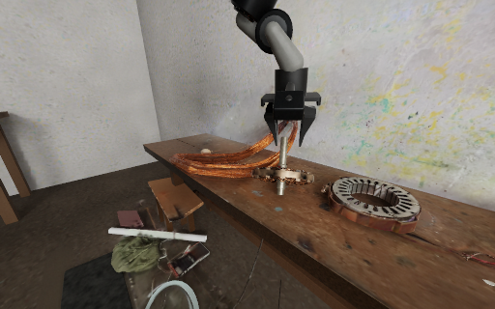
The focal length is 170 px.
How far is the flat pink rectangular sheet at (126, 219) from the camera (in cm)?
105.2
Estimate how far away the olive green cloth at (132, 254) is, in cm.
78.5
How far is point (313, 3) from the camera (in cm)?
53.9
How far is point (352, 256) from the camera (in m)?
0.24
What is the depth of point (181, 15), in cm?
110.7
